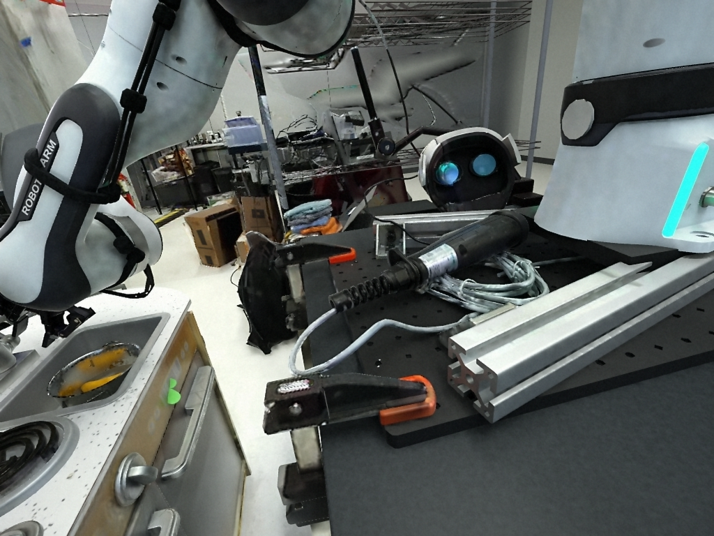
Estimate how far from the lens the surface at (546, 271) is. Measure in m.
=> 0.356 metres
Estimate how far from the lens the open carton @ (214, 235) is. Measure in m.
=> 2.335 metres
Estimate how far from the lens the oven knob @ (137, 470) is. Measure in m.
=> 0.388 metres
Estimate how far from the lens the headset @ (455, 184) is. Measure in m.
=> 0.550 metres
